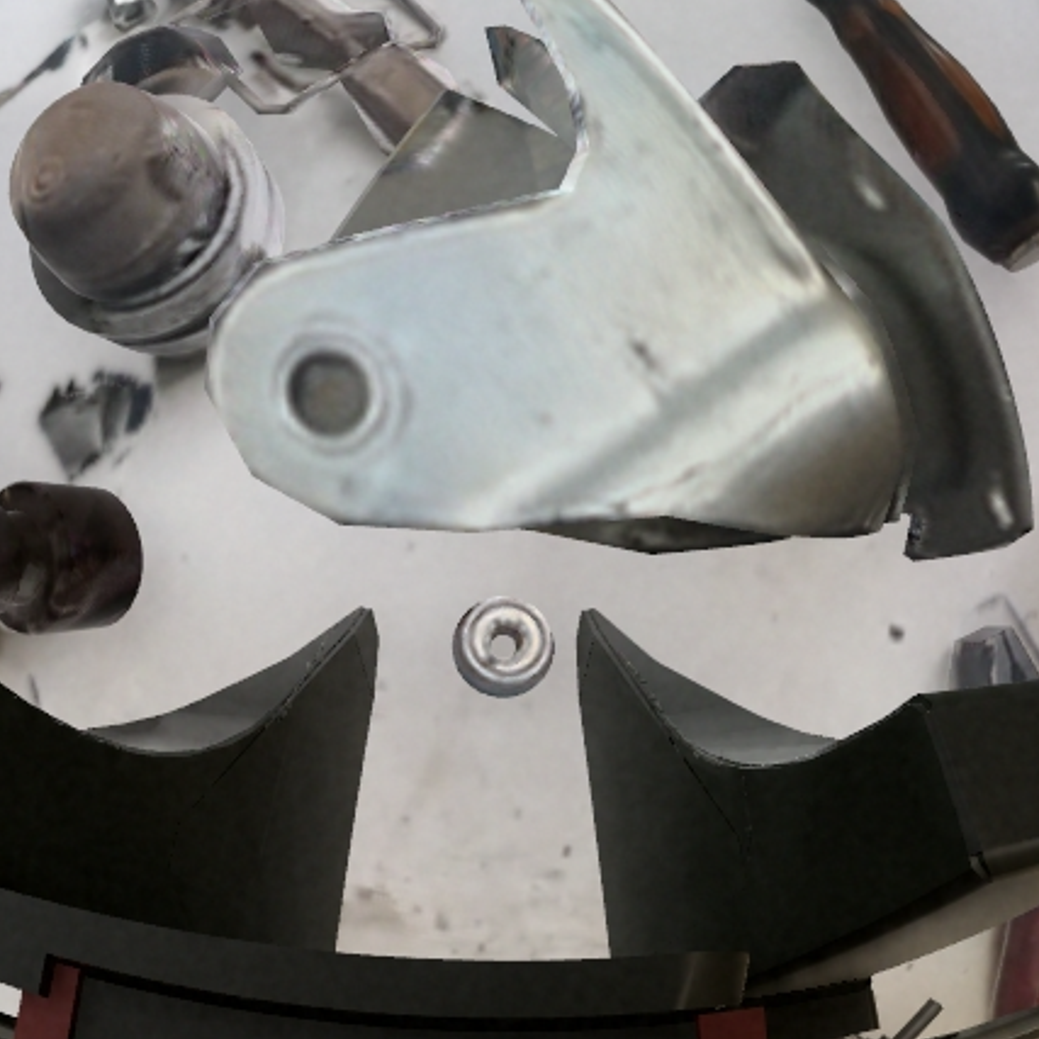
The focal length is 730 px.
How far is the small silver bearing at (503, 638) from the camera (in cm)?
15.2
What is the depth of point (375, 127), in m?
0.17
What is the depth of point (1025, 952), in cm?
12.9
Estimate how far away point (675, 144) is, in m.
0.09
